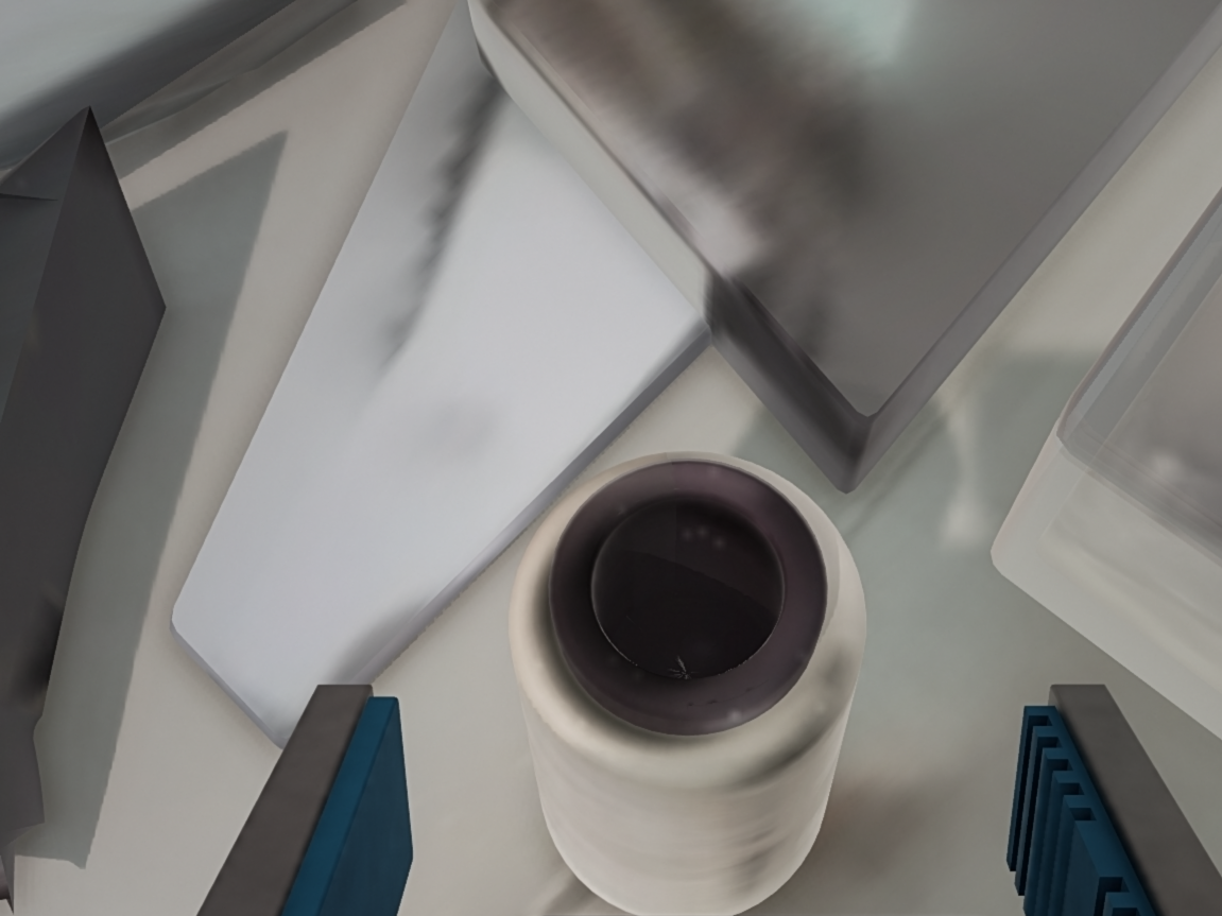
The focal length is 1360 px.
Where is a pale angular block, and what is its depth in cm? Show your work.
Position in the image: (531, 284)
Endpoints: (197, 555), (579, 177)
Size in pixels = sqrt((579 - 197)**2 + (555 - 177)**2) = 537 px
True size ~ 11.7 cm
Distance = focal length * true size / size in pixels = 1360 * 11.7 / 537 = 29.6 cm
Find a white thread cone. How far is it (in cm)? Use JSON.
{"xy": [680, 584], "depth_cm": 19.2}
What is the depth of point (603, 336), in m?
0.291
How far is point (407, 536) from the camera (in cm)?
27.3
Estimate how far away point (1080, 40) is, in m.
0.288
